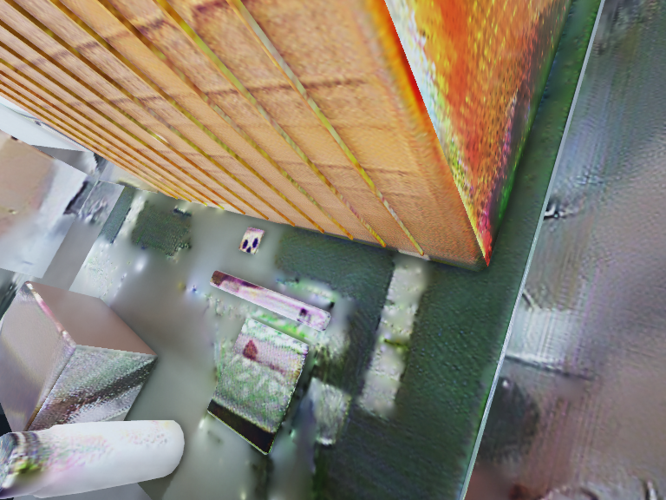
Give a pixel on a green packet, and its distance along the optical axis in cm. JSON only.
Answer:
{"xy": [272, 378], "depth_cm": 45.1}

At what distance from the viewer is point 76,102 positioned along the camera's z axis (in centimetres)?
40.3

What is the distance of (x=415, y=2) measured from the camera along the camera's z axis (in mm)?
163

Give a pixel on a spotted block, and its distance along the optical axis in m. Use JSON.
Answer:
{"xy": [254, 240], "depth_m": 0.564}

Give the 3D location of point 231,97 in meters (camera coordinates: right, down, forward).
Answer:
(-0.071, -0.107, 0.251)

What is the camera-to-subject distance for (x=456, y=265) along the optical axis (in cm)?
39.9

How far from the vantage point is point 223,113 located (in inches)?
10.92

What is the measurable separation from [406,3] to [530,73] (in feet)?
0.883

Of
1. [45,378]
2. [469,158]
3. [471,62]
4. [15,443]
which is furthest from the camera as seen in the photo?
[45,378]

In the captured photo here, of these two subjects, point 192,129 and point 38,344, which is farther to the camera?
point 38,344

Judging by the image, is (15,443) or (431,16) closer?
(431,16)

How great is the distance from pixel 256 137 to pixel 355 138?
0.102 meters

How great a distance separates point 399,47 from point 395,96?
0.025 meters

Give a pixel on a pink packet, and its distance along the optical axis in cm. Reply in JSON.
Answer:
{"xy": [265, 298], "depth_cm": 49.5}

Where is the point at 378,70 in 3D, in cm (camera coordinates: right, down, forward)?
(2.2, -8.5, 17.1)

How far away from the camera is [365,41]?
157 mm

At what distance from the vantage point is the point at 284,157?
0.312 metres

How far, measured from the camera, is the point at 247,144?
318mm

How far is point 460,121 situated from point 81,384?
1.865 feet

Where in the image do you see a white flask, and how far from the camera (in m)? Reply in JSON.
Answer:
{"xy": [42, 463], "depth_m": 0.355}

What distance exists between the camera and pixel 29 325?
1.789 ft
